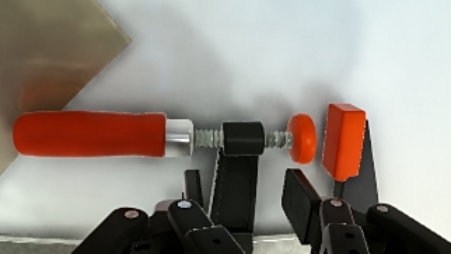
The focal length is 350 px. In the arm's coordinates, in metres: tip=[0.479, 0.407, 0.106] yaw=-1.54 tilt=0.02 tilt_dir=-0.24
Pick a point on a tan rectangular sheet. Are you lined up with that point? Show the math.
Tan rectangular sheet: at (10, 31)
Where the gripper would land: (238, 178)
Offset right in the picture: about -0.122 m
Offset up in the picture: about 0.077 m
Picture right, in the arm's axes = (cos(yaw), sin(yaw)) = (cos(-1.54), sin(-1.54)) = (0.031, -1.000)
Picture up, in the arm's axes = (-sin(yaw), cos(yaw)) = (1.000, 0.031)
Move = offset right * picture right + offset up * picture up = -0.122 * (0.031, -1.000) + 0.077 * (1.000, 0.031) = (0.073, 0.124) m
Goal = tip + move = (0.479, 0.407) + (0.073, 0.124) = (0.552, 0.531) m
Distance to move = sqrt(0.073^2 + 0.124^2) = 0.144 m
Lined up (within 0.02 m)? 0.144 >= 0.02, so no
